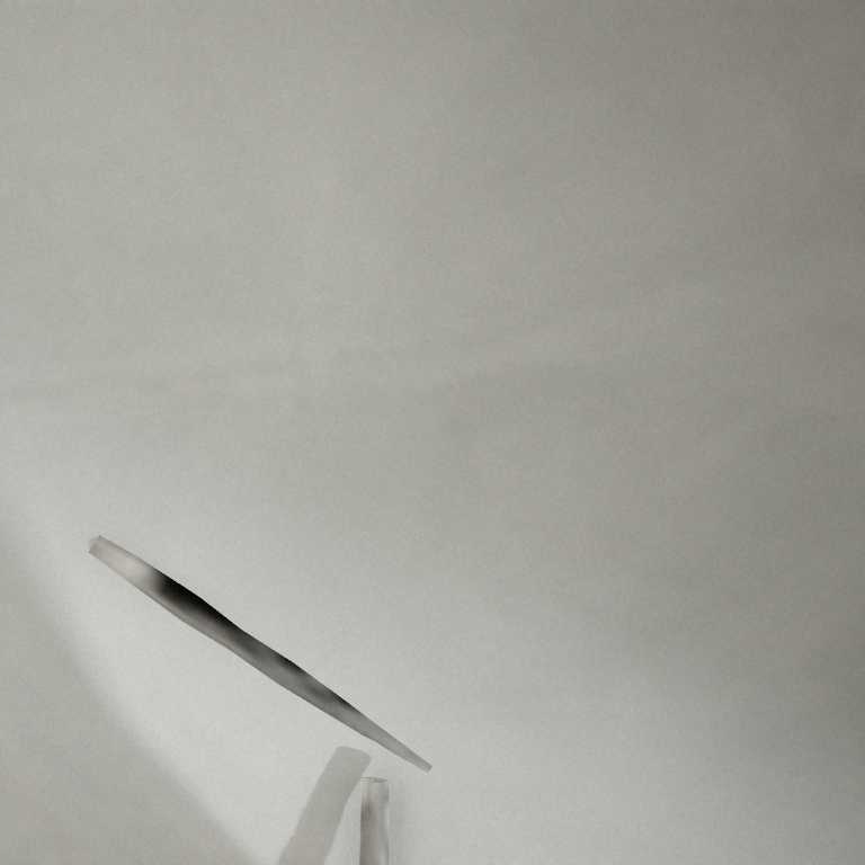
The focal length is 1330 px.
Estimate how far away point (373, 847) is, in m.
0.098
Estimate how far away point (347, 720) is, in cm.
9.9
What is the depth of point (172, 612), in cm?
10.0
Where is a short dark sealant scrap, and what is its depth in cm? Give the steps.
Location: (115, 556)
Endpoints: (93, 544), (431, 769)
Apparent span = sqrt((431 - 93)^2 + (769 - 544)^2) = 406 px
Real span ≈ 3.0 cm
Distance from the camera = focal length * real span / apparent span = 1330 * 3.0 / 406 = 9.8 cm
